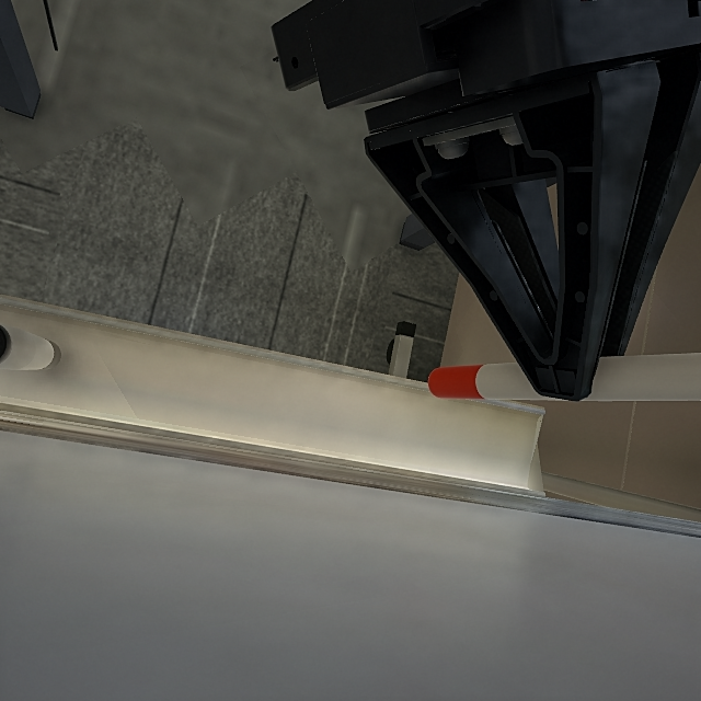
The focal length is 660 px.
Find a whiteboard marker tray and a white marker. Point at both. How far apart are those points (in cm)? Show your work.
Whiteboard marker tray: at (295, 422), depth ≈ 26.4 cm
White marker: at (634, 372), depth ≈ 15.6 cm
Difference in the image plane ≈ 9.3 cm
Depth difference = 26.4 - 15.6 = 10.8 cm
Total distance = √(difference in the image plane² + depth difference²) = √(9.3² + 10.8²) = 14.3 cm
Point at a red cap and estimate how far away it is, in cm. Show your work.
Position in the image: (454, 387)
Edge pixels: (456, 365), (456, 398)
Apparent size = 398 - 365 = 33 px
True size ≈ 1.0 cm
Depth = focal length × true size / apparent size = 660 × 1.0 / 33 = 20.0 cm
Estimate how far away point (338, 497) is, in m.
0.202
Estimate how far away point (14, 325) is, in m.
0.235
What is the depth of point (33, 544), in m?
0.092
